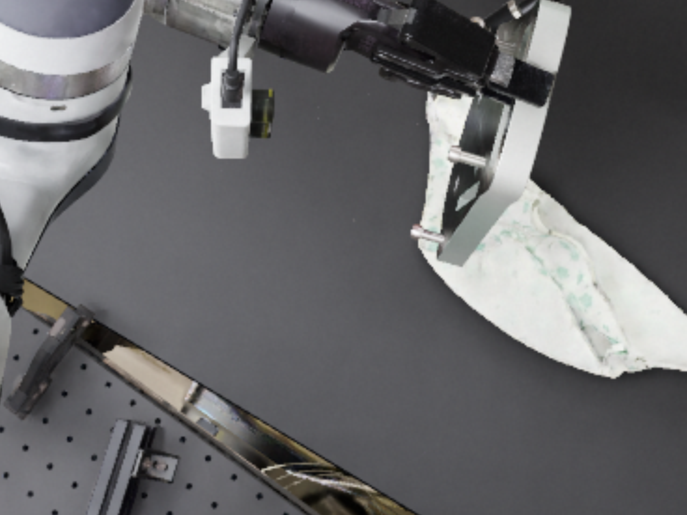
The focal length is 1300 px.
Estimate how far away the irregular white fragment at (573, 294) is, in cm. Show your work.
Real span: about 12.2 cm
Endpoints: (529, 347), (612, 248)
Span in pixels = sqrt((612 - 529)^2 + (347 - 248)^2) = 129 px
Distance from the camera = focal length * real span / span in pixels = 1300 * 12.2 / 129 = 122.9 cm
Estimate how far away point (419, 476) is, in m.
1.21
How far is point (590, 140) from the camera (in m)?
1.28
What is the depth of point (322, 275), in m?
1.26
